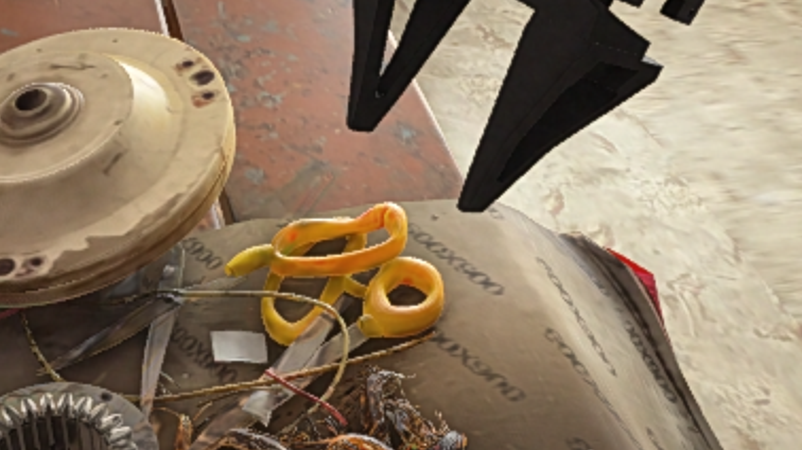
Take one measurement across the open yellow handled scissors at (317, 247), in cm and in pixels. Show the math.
Real size ≈ 13.3 cm
Edges: (159, 278), (406, 231)
Apparent size = sqrt((406 - 159)^2 + (278 - 231)^2) = 251 px
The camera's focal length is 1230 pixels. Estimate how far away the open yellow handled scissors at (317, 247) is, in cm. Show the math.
Distance = focal length * real size / apparent size = 1230 * 13.3 / 251 = 65.2 cm
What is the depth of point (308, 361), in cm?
60.1
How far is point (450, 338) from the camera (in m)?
0.613
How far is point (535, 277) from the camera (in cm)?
65.9
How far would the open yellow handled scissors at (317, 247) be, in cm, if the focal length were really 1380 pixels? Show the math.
Distance = focal length * real size / apparent size = 1380 * 13.3 / 251 = 73.1 cm
